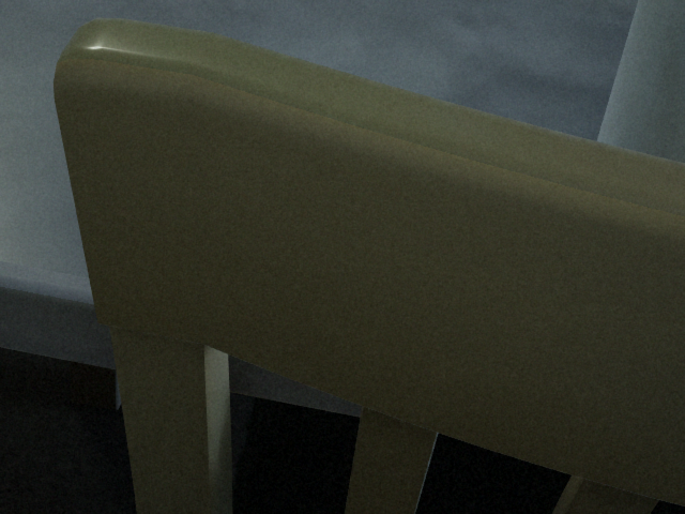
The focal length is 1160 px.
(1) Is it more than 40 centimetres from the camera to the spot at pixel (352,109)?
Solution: No
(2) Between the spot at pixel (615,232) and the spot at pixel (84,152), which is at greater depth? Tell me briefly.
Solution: The spot at pixel (84,152) is the farther one.
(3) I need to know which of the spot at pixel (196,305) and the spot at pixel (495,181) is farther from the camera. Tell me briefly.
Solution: The spot at pixel (196,305) is the more distant one.
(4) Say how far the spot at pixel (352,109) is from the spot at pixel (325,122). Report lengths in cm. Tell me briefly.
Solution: Just about 0.6 centimetres.
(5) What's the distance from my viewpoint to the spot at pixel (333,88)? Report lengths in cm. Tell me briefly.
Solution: It's roughly 23.1 centimetres from the lens.
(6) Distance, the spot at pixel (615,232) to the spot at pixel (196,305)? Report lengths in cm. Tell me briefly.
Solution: Approximately 11.9 centimetres.
